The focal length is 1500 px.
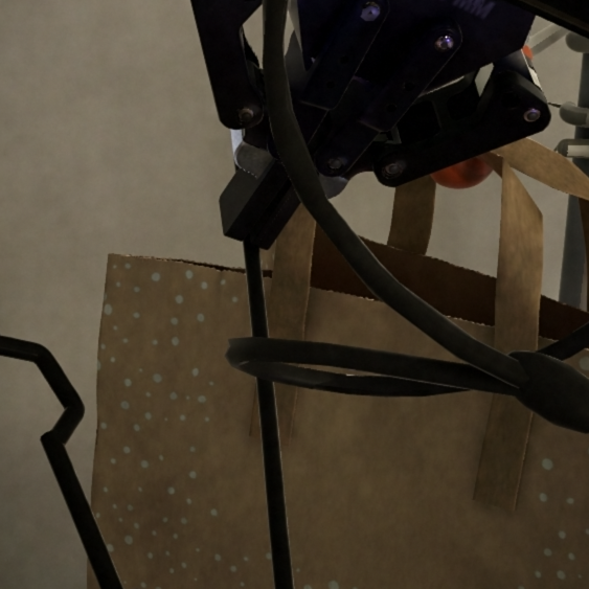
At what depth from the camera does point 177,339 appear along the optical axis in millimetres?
689

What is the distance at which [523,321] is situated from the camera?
2.018 feet

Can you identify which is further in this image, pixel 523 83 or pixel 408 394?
pixel 523 83

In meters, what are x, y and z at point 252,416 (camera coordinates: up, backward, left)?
(-0.056, -0.686, 0.019)

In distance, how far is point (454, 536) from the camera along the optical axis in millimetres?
648

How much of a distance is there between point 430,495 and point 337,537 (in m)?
0.053

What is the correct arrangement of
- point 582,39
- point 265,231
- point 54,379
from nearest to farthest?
point 54,379 < point 265,231 < point 582,39

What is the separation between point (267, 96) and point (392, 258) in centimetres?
40.5

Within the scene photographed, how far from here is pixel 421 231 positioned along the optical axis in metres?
0.692

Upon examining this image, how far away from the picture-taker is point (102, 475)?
72.1 cm

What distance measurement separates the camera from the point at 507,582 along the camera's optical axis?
2.087 ft

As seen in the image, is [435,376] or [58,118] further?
[58,118]

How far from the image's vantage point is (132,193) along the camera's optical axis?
950 mm

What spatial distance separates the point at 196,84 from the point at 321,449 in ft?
1.109

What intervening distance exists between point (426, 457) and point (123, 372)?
0.149 m

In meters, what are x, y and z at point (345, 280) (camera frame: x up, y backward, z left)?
(0.007, -0.735, -0.025)

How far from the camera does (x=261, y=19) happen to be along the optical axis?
36.97 inches

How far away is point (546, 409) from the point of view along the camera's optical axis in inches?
11.07

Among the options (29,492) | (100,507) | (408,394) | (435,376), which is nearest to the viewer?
(435,376)

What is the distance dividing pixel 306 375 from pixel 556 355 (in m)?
0.060

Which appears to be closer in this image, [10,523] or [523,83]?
[523,83]

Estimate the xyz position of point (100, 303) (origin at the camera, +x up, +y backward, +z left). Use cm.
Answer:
(-0.6, -97.2, 12.5)

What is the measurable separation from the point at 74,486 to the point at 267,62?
14.0 cm
